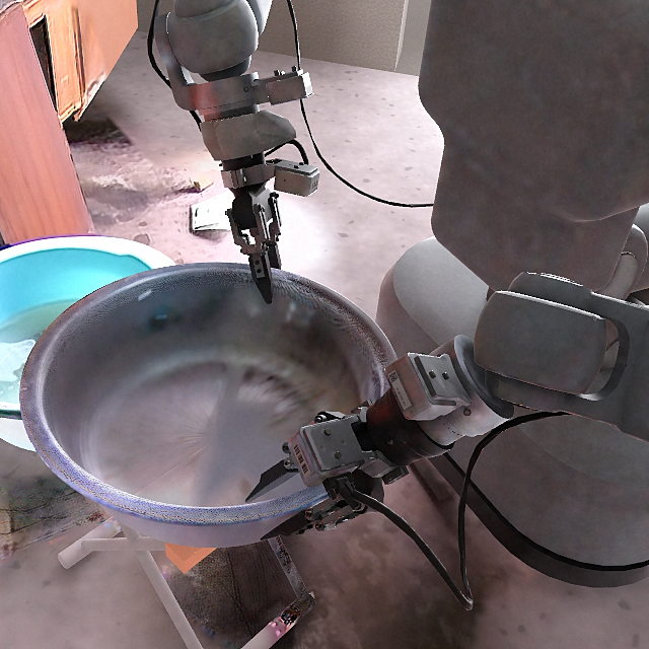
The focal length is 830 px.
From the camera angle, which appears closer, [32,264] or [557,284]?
[557,284]

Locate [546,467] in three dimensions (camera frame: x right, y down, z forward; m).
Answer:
(0.277, 0.179, 1.041)

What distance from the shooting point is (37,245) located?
1386 millimetres

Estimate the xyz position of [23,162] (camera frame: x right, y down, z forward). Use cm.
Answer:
(-51.5, -27.7, 142.6)

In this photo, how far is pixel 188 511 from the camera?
0.704 meters

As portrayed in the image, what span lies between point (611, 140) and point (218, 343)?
0.504m

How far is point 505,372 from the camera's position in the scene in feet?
1.926

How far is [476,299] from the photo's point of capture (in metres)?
1.217

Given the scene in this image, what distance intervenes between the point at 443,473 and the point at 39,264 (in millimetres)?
750

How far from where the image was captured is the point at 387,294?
1.274m

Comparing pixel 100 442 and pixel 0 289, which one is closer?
pixel 100 442

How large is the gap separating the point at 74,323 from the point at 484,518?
0.632 m

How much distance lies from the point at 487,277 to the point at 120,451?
455 millimetres

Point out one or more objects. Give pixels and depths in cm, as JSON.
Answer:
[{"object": "small stand", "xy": [93, 538], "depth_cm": 111.2}]

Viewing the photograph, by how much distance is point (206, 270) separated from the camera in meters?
0.974

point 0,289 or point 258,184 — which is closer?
point 258,184

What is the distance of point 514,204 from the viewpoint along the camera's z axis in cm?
88.5

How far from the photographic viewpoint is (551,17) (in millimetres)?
741
